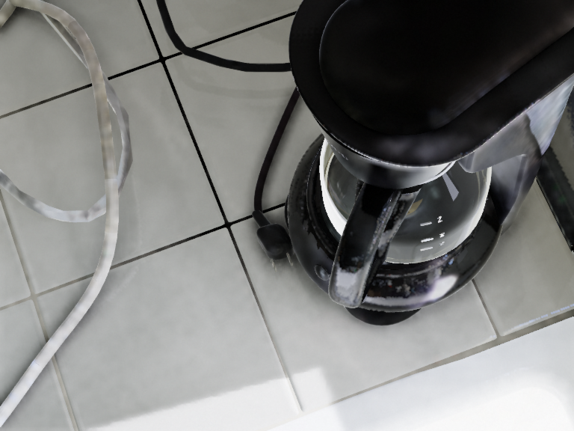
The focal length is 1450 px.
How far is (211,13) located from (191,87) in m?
0.068

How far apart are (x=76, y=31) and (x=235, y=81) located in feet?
0.424

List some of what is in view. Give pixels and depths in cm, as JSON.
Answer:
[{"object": "black power cord", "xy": [276, 245], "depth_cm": 106.9}, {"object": "white cable", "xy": [43, 356], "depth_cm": 105.3}]

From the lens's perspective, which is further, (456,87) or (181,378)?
(181,378)

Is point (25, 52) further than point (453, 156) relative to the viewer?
Yes

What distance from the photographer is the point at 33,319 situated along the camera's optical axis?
1075 millimetres

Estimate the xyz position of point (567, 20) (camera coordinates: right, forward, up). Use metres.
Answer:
(0.169, 0.873, 0.117)

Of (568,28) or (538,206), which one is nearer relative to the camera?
(568,28)

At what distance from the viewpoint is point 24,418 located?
1046 millimetres

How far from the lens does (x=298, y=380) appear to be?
1.045 meters

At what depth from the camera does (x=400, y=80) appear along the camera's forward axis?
847 mm

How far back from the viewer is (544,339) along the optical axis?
1048 millimetres

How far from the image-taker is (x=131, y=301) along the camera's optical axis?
1076 mm

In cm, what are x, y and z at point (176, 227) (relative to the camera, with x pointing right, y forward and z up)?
(-8.4, 109.7, -0.9)

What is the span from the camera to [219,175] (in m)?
1.112

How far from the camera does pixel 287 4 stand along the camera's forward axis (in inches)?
45.95

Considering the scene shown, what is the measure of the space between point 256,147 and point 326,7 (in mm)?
252

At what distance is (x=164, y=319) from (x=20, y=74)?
241 millimetres
